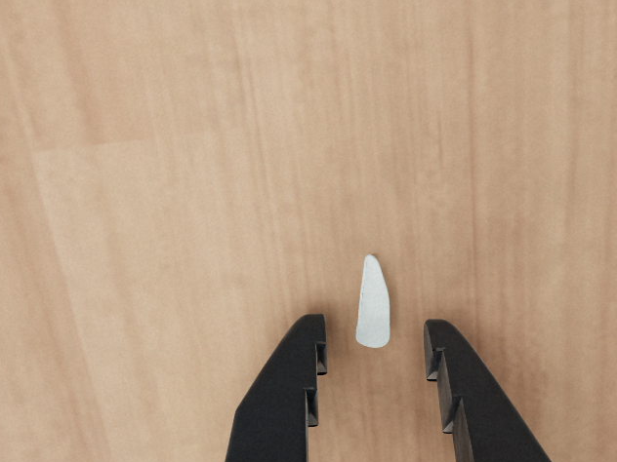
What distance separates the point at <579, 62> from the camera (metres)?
0.107 metres

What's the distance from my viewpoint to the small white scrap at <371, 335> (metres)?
0.122 metres

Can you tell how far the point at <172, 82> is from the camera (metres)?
0.106 metres

